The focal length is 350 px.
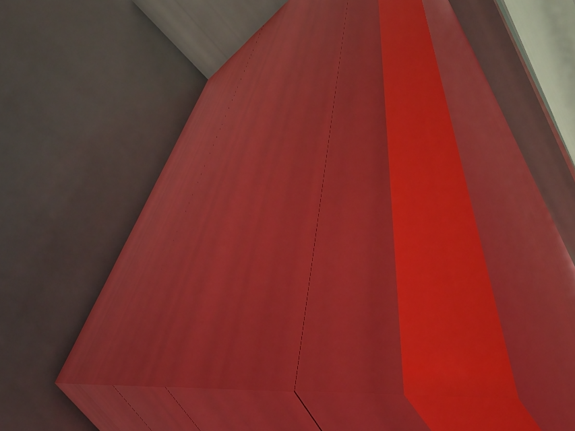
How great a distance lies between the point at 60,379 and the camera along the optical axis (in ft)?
0.31

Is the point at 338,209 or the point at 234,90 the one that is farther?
the point at 234,90

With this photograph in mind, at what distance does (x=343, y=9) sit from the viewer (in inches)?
3.23

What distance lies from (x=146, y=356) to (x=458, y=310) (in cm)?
5.6

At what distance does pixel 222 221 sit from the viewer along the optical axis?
0.07 m

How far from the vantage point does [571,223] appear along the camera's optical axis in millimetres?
157

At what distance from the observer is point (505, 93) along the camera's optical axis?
128mm

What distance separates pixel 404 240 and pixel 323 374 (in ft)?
0.05

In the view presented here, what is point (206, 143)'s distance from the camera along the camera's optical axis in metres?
0.11

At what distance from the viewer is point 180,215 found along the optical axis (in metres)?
0.09

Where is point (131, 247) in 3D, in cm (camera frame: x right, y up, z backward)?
(-5.0, -1.0, -11.3)

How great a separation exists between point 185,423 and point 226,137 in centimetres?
6.9

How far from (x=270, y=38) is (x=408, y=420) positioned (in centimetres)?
12.4

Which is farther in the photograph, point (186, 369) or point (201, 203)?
point (201, 203)

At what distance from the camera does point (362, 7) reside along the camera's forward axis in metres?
0.07

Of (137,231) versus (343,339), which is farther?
(137,231)

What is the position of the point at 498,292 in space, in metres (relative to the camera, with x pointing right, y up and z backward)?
(0.017, -0.006, -0.027)

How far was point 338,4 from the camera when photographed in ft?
0.28

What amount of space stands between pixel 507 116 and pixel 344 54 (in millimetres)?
100

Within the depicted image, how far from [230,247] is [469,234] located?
0.135 feet

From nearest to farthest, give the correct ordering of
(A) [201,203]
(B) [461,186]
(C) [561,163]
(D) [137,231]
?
(B) [461,186], (A) [201,203], (D) [137,231], (C) [561,163]

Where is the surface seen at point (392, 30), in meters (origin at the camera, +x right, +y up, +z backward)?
(0.018, 0.032, -0.059)

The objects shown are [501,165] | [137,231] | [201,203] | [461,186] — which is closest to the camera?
[461,186]
